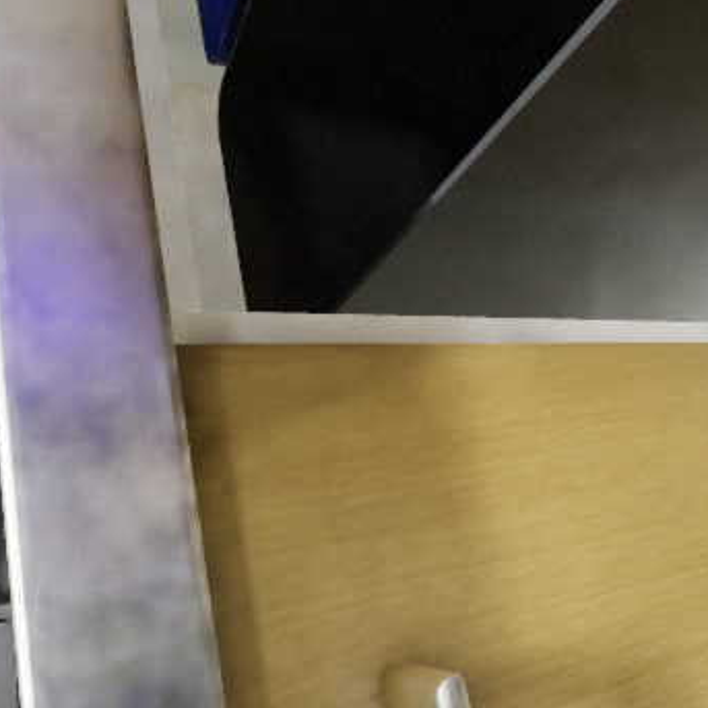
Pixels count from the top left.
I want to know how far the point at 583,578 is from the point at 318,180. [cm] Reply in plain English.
The direct distance between the point at 583,578 and the point at 318,180 works out to 40.2 cm.
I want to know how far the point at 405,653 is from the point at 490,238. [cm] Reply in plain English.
The direct distance between the point at 405,653 and the point at 490,238 works out to 18.6 cm.
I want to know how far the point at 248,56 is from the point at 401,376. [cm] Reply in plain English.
The direct distance between the point at 248,56 and the point at 401,376 works out to 35.0 cm.
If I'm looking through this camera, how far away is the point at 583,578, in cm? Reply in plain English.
Seen from the camera, the point at 583,578 lies at a depth of 23.1 cm.
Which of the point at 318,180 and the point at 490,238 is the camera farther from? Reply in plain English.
Comparing the point at 490,238 and the point at 318,180, the more distant object is the point at 318,180.
